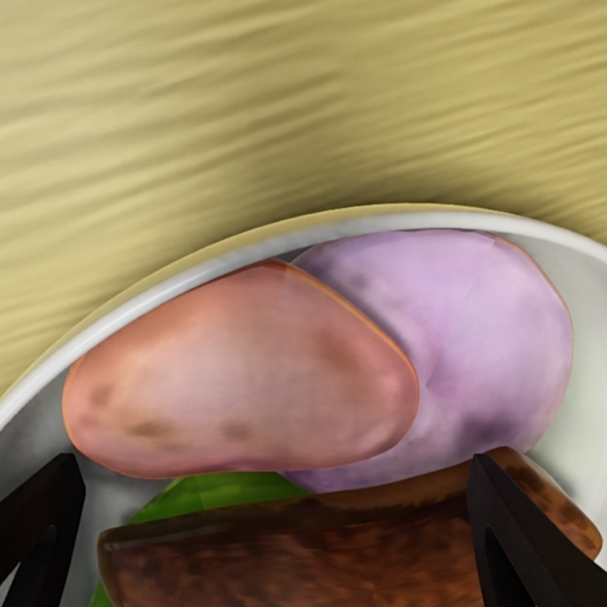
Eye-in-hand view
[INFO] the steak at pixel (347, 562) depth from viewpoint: 6.0 inches
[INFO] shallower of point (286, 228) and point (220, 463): Point (286, 228)
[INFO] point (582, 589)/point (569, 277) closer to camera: Point (582, 589)
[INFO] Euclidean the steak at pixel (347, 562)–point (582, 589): 3.1 inches
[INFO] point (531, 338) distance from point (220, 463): 3.1 inches
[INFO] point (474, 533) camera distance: 5.0 inches
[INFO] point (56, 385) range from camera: 4.7 inches
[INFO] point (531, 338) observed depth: 5.4 inches
